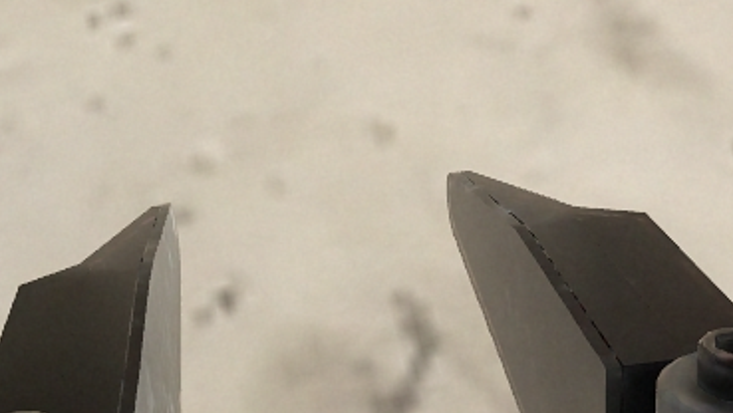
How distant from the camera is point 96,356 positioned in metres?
0.087

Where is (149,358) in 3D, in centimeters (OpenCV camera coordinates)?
(-1.8, 1.3, 9.2)

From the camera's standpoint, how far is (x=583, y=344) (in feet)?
0.283

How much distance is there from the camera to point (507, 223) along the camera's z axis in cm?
10.7

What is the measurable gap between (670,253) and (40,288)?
0.056 meters

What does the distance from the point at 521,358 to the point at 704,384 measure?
0.035m

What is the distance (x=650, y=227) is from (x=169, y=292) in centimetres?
4.9

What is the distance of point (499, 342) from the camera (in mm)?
118

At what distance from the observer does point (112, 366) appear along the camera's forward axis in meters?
0.085

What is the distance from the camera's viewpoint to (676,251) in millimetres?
98

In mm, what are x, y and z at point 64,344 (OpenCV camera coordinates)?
(-25, 11, 89)

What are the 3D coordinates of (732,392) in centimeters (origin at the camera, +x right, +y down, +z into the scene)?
(2.3, 1.2, 7.3)

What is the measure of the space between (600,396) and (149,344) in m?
0.037

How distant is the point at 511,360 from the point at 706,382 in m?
0.040

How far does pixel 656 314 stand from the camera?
0.288 feet

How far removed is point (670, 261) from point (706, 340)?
0.022 meters

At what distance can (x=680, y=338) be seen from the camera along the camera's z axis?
0.276 feet

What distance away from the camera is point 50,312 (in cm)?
9.4
